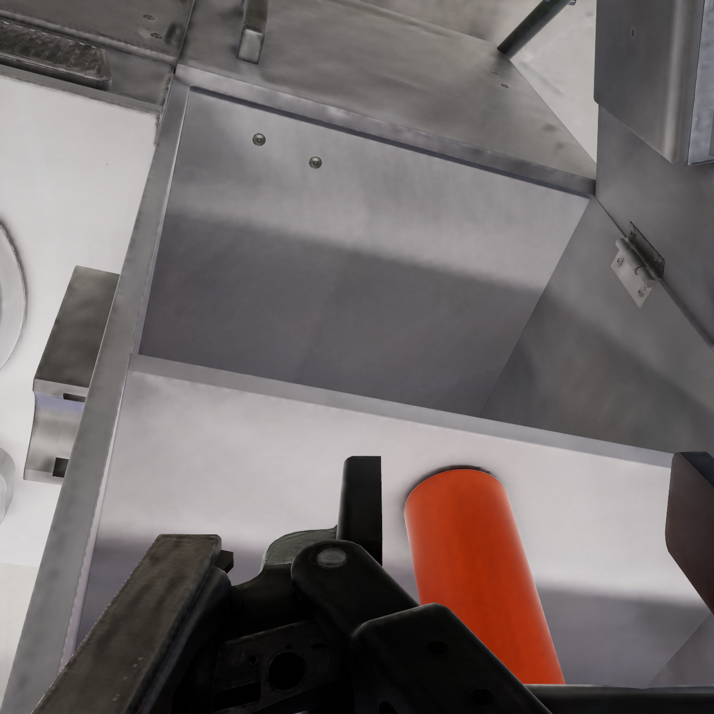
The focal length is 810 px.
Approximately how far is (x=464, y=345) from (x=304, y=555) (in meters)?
0.43

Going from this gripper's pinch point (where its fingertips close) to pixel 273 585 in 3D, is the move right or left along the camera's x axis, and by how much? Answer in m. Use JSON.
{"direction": "left", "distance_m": 0.046}

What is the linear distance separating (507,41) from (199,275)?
0.37 metres

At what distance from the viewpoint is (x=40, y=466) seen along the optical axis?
0.894ft

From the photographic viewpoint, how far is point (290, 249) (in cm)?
48.4

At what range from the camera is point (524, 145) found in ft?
1.61

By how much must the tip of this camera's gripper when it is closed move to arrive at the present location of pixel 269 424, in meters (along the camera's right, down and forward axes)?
(-0.060, -0.007, 0.075)

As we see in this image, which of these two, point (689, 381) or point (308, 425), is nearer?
point (308, 425)

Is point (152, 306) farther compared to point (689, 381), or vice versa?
point (152, 306)

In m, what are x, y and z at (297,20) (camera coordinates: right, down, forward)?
(-0.042, -0.236, 0.567)

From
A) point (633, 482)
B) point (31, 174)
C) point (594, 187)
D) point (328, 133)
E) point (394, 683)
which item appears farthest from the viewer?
point (594, 187)

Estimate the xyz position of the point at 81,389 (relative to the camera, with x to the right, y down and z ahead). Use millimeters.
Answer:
(-86, 10, 254)

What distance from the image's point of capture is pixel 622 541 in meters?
0.29

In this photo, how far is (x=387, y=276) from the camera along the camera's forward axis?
50.2 cm

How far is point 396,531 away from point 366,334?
25.9 cm

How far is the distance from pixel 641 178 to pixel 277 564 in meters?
0.34

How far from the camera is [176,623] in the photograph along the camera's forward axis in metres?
0.10

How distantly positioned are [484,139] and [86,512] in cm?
36.1

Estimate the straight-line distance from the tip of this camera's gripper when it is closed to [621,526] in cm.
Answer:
13.7

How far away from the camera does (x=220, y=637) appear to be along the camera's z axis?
11.1cm

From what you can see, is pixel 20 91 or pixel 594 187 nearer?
pixel 20 91

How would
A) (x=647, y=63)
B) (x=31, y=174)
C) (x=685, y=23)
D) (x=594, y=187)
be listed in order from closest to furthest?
(x=685, y=23) < (x=647, y=63) < (x=31, y=174) < (x=594, y=187)

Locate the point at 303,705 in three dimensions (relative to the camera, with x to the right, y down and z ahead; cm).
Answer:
(-0.8, 5.1, 11.8)

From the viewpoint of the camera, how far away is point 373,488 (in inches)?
5.73

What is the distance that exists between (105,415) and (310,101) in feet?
0.90

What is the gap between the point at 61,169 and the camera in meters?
0.35

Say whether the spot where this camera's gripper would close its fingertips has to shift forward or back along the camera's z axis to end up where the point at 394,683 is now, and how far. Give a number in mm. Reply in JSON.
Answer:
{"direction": "back", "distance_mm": 81}
